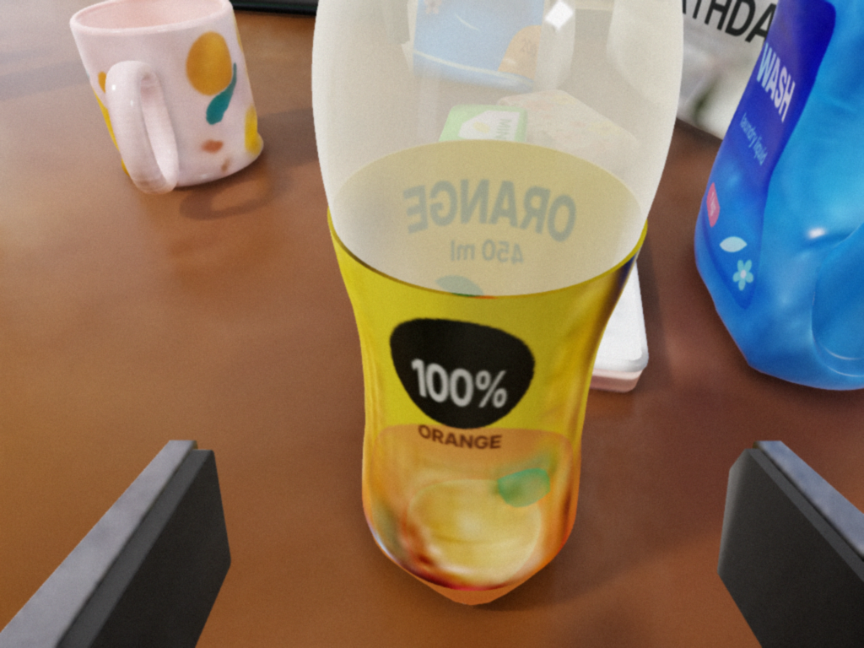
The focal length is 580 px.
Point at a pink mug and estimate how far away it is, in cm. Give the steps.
Pixel: (176, 112)
Edges: (99, 106), (247, 68)
Apparent span = √((247 − 99)² + (106 − 68)²) = 153 px
True span ≈ 9.3 cm
Depth = focal length × true span ÷ apparent span = 580 × 9.3 ÷ 153 = 35.3 cm
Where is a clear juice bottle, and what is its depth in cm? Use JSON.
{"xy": [502, 266], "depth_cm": 9.4}
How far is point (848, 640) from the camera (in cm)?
6.6
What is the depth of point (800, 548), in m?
0.07
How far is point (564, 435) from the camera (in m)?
0.14
